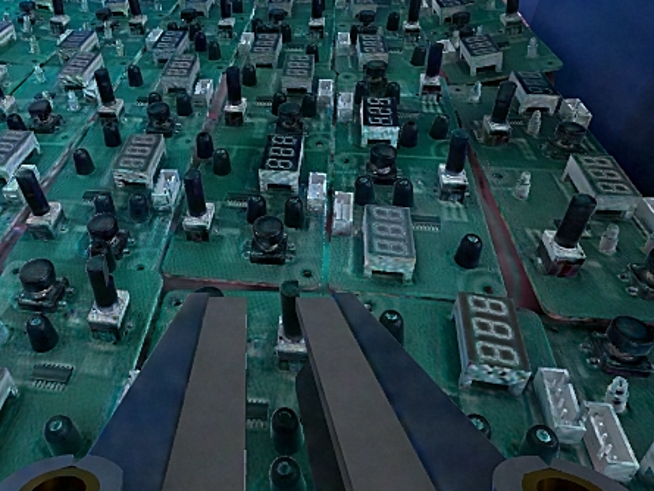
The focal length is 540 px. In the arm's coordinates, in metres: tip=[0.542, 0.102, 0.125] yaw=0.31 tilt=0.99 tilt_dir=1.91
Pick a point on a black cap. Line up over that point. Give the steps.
Black cap: at (291, 428)
Where the gripper would land: (273, 426)
Gap right in the image ≈ 0.004 m
Gap up in the image ≈ -0.006 m
Image right, in the arm's axes = (cos(yaw), sin(yaw)) = (cos(0.31), sin(0.31)) = (0.952, 0.305)
Image up, in the arm's axes = (-sin(yaw), cos(yaw)) = (-0.305, 0.952)
Move = gap right × image right + gap up × image up = 0.004 × (0.952, 0.305) + (-0.006) × (-0.305, 0.952) = (0.006, -0.004) m
Target = tip + move = (0.542, 0.102) + (0.006, -0.004) = (0.548, 0.098) m
Length of the move = √(0.006² + (-0.004)²) = 0.007 m
Lined up to begin with (within 0.02 m)? 0.007 < 0.02, so yes
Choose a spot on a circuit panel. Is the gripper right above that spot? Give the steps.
Circuit panel: at (448, 19)
Where the gripper would land: (273, 426)
Gap right in the image ≈ 0.114 m
Gap up in the image ≈ 0.243 m
Image right, in the arm's axes = (cos(yaw), sin(yaw)) = (cos(0.31), sin(0.31)) = (0.952, 0.305)
Image up, in the arm's axes = (-sin(yaw), cos(yaw)) = (-0.305, 0.952)
Move = gap right × image right + gap up × image up = 0.114 × (0.952, 0.305) + 0.243 × (-0.305, 0.952) = (0.034, 0.266) m
Target = tip + move = (0.542, 0.102) + (0.034, 0.266) = (0.576, 0.368) m
Length of the move = √(0.034² + 0.266²) = 0.268 m
Lined up (within 0.02 m)? 0.268 ≥ 0.02, so no
